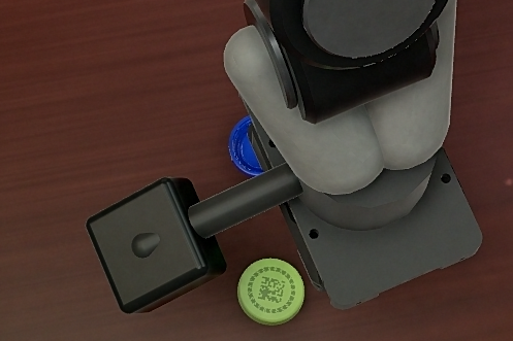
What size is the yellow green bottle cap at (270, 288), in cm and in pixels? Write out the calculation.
Actual size ~ 3.1 cm
Edges: (270, 258), (270, 325)
Size in the image = 325 - 258 = 67 px
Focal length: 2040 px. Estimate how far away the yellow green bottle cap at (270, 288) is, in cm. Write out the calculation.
Depth = focal length * actual size / size in the image = 2040 * 3.1 / 67 = 94.4 cm
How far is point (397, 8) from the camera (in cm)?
64.8
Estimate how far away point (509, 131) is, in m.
0.97
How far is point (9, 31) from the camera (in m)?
0.97
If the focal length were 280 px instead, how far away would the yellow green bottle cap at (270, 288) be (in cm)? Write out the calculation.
Depth = focal length * actual size / size in the image = 280 * 3.1 / 67 = 13.0 cm
